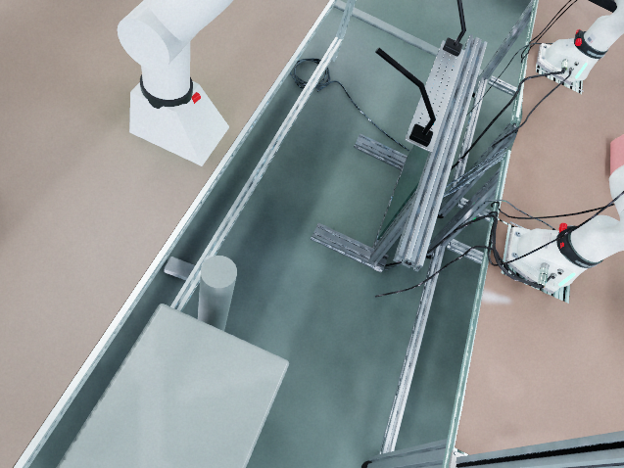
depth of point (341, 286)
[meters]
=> 2.08 metres
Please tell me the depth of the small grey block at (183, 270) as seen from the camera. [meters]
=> 1.91 metres
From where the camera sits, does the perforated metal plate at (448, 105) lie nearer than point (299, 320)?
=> yep
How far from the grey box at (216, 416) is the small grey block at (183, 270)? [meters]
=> 0.89 metres
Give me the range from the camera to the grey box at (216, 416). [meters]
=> 1.12 metres
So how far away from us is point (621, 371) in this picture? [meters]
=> 1.32 metres
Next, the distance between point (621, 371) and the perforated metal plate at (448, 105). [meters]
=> 1.02 metres
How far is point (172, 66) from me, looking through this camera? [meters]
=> 1.13 metres
